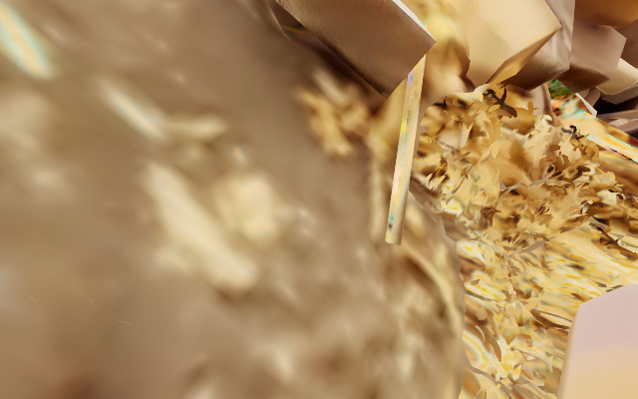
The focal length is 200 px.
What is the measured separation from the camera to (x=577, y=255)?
0.171 meters

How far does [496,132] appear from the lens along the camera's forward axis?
0.482 feet

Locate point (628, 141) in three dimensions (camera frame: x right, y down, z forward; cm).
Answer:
(28.2, -5.3, 18.2)

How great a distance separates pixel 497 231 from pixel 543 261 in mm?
53

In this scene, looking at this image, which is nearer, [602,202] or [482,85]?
[482,85]

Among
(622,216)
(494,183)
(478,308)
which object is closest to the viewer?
(478,308)

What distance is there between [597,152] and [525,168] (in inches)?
3.37

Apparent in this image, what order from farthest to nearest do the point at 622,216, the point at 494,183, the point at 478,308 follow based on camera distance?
1. the point at 622,216
2. the point at 494,183
3. the point at 478,308

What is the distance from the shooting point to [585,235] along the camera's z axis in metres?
0.175

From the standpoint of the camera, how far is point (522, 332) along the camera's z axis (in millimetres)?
134

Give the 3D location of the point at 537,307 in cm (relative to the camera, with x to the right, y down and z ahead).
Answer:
(17.3, 8.6, 15.8)

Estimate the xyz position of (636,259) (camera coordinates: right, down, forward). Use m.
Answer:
(0.259, 0.049, 0.163)

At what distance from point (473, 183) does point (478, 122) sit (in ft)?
0.147

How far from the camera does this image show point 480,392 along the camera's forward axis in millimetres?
112

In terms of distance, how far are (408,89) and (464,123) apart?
5.0 cm

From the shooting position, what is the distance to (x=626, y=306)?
0.025 m

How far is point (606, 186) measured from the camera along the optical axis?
17.7 cm

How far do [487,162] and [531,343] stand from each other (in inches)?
5.20

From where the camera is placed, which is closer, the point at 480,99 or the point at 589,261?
the point at 480,99

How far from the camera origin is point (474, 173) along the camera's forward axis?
15.7cm

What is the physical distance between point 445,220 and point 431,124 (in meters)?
0.074

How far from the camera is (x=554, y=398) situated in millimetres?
123

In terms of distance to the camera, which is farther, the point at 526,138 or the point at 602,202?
the point at 602,202
